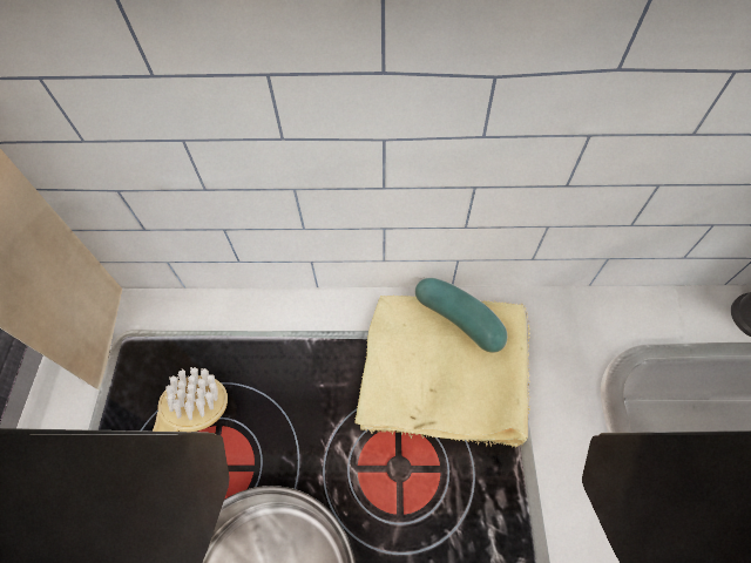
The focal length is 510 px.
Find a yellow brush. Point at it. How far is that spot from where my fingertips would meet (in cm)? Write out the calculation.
Where the fingertips would meet: at (406, 456), depth ≈ 9.5 cm
Yellow brush: at (190, 414), depth ≈ 30.5 cm
Forward = object depth - fingertip depth = 30.5 - 9.5 = 21.0 cm
Right of the fingertips ≈ -11.6 cm
Down from the fingertips ≈ 4.7 cm
Distance = sqrt(forward^2 + right^2 + down^2) = sqrt(21.0^2 + (-11.6)^2 + 4.7^2) = 24.4 cm
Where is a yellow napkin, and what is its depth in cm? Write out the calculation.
Location: (412, 394)
Edge pixels: (365, 362), (527, 376)
Size in the image = sqrt((527 - 365)^2 + (376 - 362)^2) = 163 px
True size ≈ 10.6 cm
Distance from the camera = focal length * true size / size in the image = 510 * 10.6 / 163 = 33.2 cm
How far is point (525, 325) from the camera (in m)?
0.352
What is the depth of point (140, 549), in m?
0.062
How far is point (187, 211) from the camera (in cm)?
30.2
